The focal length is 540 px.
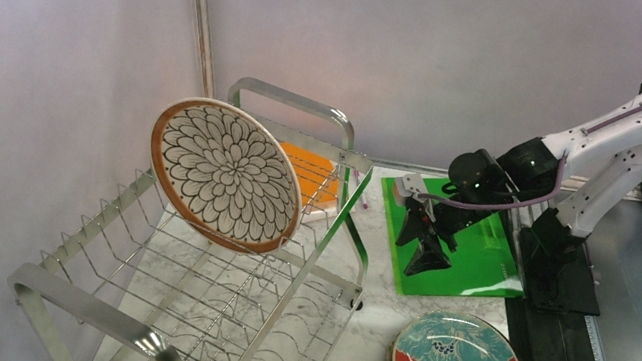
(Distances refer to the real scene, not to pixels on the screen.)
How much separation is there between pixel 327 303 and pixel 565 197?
0.636 metres

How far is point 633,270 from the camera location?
1.108 m

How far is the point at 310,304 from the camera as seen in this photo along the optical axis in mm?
1002

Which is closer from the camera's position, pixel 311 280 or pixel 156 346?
pixel 156 346

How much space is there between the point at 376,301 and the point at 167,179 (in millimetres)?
504

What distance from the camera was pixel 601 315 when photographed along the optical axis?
1.027 m

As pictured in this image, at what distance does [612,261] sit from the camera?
112.1 centimetres

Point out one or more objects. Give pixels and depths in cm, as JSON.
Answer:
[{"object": "white petal pattern plate", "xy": [260, 205], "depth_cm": 65.9}]

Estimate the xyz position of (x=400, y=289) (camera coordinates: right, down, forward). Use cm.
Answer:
(15.4, 20.9, 103.8)

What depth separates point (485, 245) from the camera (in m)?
1.118

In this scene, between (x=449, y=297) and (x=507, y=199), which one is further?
(x=449, y=297)

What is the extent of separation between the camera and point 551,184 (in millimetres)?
788

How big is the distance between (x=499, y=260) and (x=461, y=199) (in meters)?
0.321

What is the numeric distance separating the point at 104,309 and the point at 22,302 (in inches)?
5.02

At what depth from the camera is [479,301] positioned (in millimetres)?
1034

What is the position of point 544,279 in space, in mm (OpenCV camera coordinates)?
(437, 193, 1044)

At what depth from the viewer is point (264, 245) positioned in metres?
0.658

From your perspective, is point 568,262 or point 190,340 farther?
point 568,262
